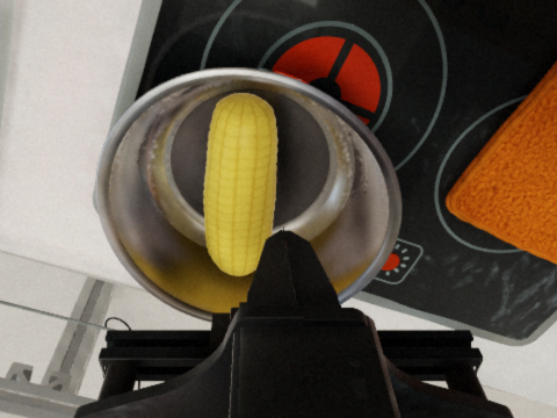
Input: Compute the depth of the yellow corn at (245, 195) in camera coordinates. I need it in centimeters. Tell me briefly.
Output: Depth: 19.4 centimeters.
Input: Which one is deeper in the image, the spot at (160, 199) or the spot at (95, 38)? Answer in a sentence.
Output: That's the spot at (160, 199).
Input: i need the depth for the spot at (363, 228)
I need it in centimeters. Tell me briefly.
Output: Around 21.5 centimeters.
Input: More than 8 centimeters between the camera and the spot at (187, 357)?
Output: Yes.
